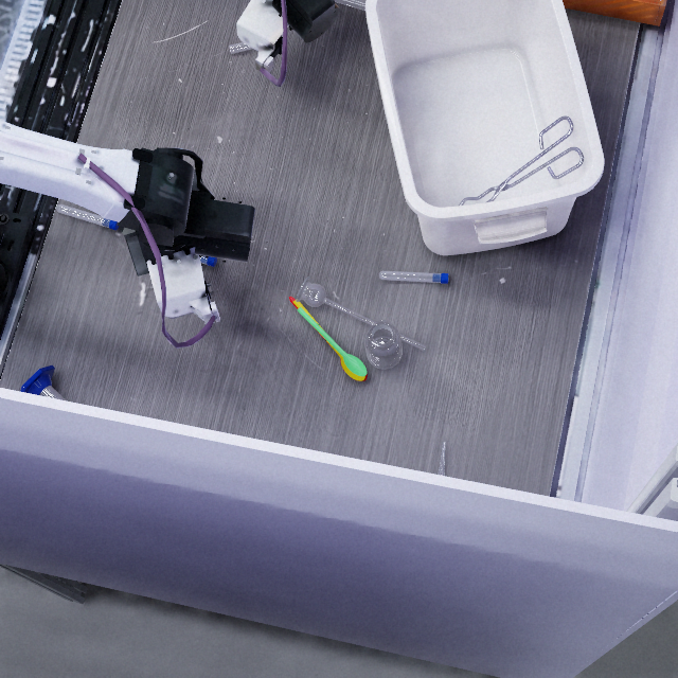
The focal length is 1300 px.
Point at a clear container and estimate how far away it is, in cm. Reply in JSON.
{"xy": [386, 349], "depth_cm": 154.7}
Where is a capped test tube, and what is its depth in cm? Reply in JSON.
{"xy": [106, 222], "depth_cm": 168.0}
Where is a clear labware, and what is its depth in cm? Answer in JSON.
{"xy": [315, 291], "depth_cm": 160.9}
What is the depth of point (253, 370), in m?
1.614
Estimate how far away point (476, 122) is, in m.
1.699
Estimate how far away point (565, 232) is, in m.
1.645
